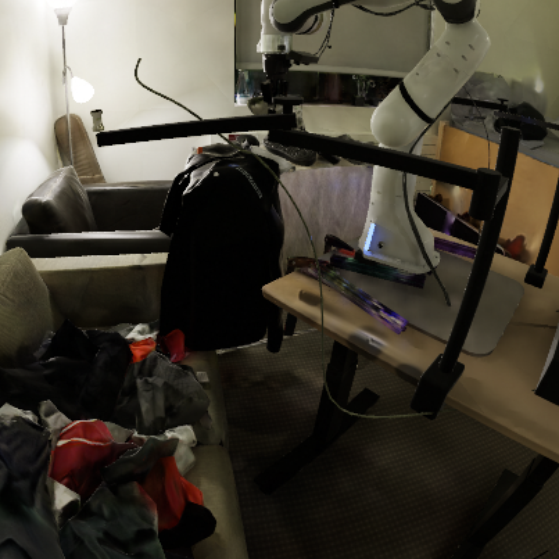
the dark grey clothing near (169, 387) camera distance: 1.0 m
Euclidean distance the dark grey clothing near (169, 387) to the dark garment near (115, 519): 0.5 m
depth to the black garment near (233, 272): 1.2 m
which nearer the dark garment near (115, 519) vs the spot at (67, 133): the dark garment near (115, 519)
